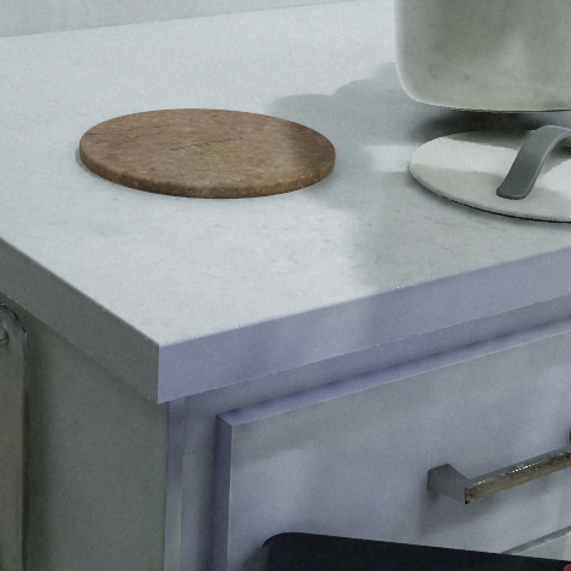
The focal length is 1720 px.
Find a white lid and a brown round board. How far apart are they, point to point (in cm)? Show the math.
White lid: at (483, 165), depth ≈ 125.8 cm
Brown round board: at (209, 165), depth ≈ 120.1 cm
Difference across the image ≈ 19.3 cm
Depth difference = 125.8 − 120.1 = 5.7 cm
Distance = √(difference across the image² + depth difference²) = √(19.3² + 5.7²) = 20.1 cm
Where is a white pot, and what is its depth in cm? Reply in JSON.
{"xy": [514, 13], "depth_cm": 127.0}
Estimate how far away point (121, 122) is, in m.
1.281
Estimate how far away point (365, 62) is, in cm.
154.5
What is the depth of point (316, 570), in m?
1.027
